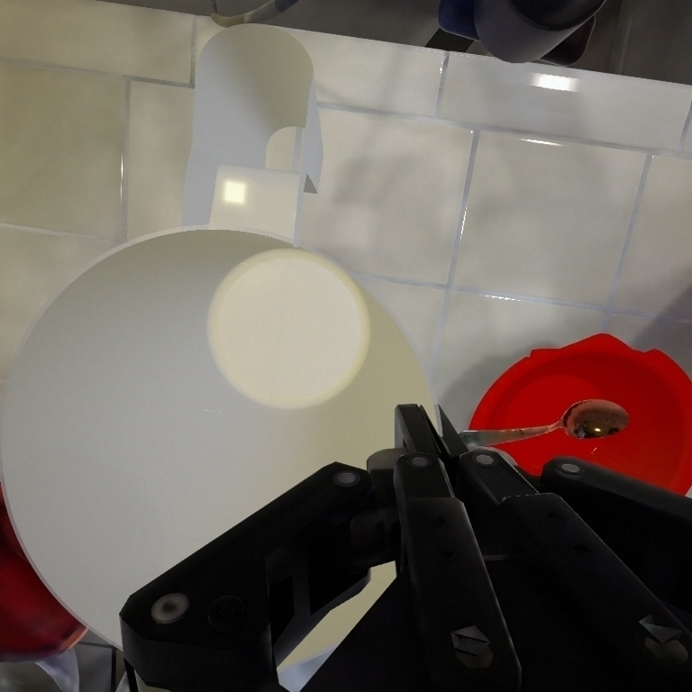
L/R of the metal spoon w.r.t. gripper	Right.
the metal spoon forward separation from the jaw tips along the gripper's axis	16.1 cm.
